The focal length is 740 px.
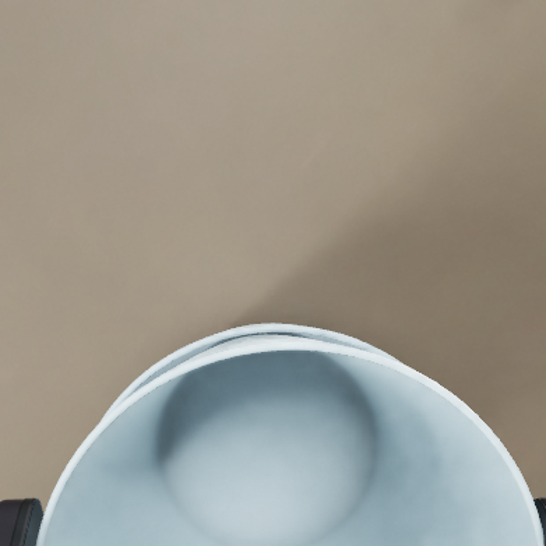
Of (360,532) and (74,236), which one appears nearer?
(360,532)

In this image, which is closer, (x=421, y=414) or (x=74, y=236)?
(x=421, y=414)

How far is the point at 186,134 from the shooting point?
21.0cm

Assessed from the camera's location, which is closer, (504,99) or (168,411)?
(168,411)

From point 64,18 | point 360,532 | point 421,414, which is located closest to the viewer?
point 421,414

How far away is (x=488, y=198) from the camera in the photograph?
0.214 meters

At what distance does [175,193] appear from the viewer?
0.691 ft

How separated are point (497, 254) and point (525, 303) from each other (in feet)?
0.054

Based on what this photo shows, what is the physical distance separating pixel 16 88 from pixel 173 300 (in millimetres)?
73

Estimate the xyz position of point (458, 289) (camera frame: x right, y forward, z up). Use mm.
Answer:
(53, 215, -5)

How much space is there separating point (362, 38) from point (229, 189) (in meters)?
0.055

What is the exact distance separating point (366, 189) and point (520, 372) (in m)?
0.069

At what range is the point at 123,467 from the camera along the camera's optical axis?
14.9 centimetres

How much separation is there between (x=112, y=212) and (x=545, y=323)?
128 millimetres

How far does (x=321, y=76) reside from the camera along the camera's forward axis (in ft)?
0.691

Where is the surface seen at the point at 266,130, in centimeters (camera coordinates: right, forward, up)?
(-0.2, 21.1, 3.9)

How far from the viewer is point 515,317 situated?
216 millimetres

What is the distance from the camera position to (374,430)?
184 mm

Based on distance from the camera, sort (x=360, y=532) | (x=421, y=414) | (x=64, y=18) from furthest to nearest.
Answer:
(x=64, y=18)
(x=360, y=532)
(x=421, y=414)

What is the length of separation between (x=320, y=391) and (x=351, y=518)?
1.30 inches

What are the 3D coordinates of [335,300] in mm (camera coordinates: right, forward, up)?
(18, 214, -8)

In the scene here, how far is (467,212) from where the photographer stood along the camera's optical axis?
21.4 cm

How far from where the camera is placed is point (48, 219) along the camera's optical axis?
21.0 cm
